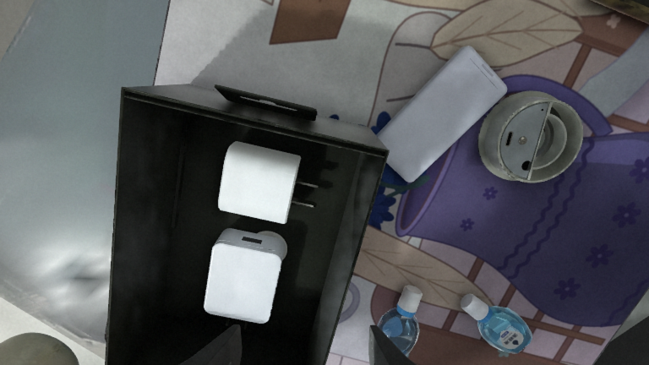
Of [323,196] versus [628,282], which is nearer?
[323,196]

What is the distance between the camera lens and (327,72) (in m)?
0.208

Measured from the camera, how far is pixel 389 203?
0.233 metres

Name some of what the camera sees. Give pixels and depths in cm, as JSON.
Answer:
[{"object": "white charger plug", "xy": [248, 260], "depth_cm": 21.7}, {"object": "round cream gadget", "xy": [504, 129], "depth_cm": 19.9}, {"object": "white slim block", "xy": [439, 118], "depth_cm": 20.9}, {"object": "blue eye drop bottle", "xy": [515, 331], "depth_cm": 24.1}]

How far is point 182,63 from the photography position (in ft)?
0.678

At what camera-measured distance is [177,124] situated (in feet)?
0.670

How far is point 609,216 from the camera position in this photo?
0.772 ft

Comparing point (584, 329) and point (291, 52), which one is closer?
point (291, 52)

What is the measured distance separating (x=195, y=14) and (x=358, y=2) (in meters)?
0.095

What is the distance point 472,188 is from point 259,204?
0.141 m

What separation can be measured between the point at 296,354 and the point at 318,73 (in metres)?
0.198

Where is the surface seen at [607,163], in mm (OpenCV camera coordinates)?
(185, -12, 224)

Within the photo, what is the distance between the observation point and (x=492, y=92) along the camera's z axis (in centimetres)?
20.4

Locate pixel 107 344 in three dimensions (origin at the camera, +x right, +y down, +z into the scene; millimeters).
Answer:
(-114, 85, 179)

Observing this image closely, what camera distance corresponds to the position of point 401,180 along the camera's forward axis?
8.98 inches

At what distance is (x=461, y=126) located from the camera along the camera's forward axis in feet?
0.690

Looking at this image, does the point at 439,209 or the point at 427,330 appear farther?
the point at 427,330

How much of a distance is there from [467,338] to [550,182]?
0.437 ft
